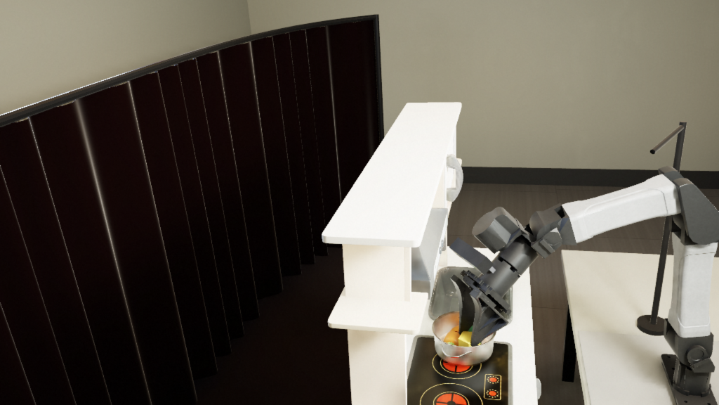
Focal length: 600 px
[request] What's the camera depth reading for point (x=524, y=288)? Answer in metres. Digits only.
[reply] 1.38
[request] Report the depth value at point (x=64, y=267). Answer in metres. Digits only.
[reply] 1.32
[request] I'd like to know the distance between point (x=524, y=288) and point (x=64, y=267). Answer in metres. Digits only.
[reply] 1.03
